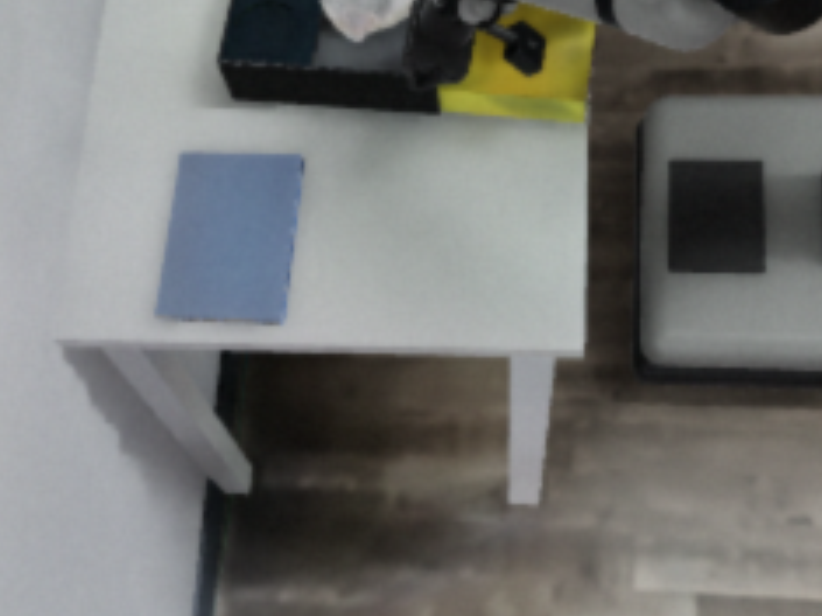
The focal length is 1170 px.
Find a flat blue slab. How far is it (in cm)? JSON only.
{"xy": [211, 232], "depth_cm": 135.1}
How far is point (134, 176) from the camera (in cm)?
139.8
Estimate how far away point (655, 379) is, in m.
1.935
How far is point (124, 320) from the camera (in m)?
1.344
